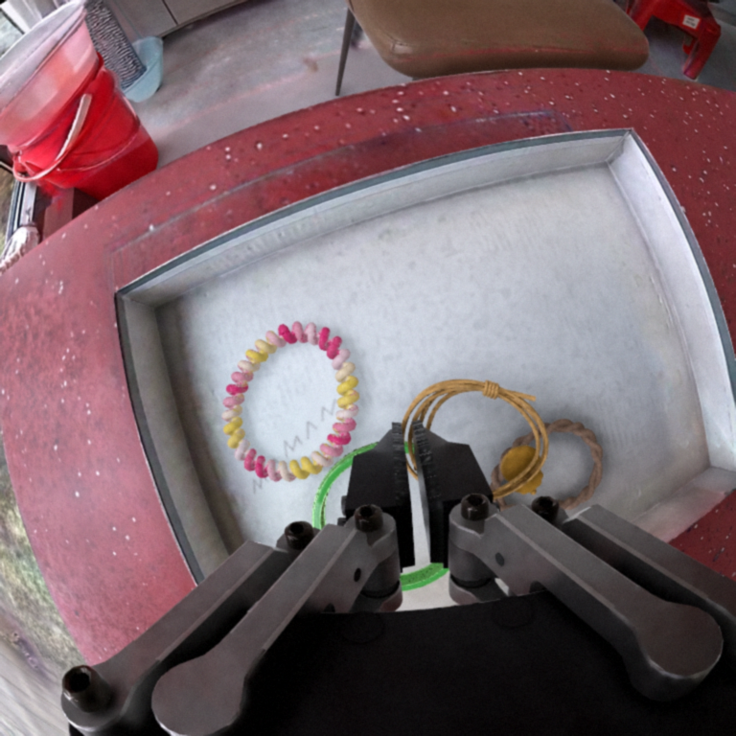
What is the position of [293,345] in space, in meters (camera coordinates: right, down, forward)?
(-0.036, -0.011, 0.177)

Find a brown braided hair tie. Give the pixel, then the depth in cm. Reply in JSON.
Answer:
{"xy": [562, 424], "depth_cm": 16.3}

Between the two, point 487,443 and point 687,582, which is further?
point 487,443

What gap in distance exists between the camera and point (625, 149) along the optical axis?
15.5 centimetres

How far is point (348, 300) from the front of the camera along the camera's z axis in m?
0.18

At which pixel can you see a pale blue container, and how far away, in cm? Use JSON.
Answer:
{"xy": [143, 86], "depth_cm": 78.5}

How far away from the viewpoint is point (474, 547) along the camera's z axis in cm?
6.0

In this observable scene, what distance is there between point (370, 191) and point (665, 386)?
19.4 cm

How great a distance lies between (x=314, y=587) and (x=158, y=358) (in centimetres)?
17.3

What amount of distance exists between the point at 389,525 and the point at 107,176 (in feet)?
3.40

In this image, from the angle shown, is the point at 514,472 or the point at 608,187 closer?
the point at 514,472

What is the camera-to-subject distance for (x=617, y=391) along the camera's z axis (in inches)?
6.65

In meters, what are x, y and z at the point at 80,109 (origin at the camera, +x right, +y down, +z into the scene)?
(-0.587, -0.528, 0.464)

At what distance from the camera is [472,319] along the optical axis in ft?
0.57

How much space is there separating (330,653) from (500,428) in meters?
0.15

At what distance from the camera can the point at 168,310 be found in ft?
0.60

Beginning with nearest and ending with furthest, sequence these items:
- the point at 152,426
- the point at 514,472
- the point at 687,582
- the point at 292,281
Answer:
1. the point at 687,582
2. the point at 514,472
3. the point at 152,426
4. the point at 292,281

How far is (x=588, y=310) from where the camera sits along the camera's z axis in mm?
172

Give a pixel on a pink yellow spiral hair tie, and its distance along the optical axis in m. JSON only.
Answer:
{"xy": [235, 402], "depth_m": 0.167}

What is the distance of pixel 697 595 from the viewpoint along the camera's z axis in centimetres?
2.6
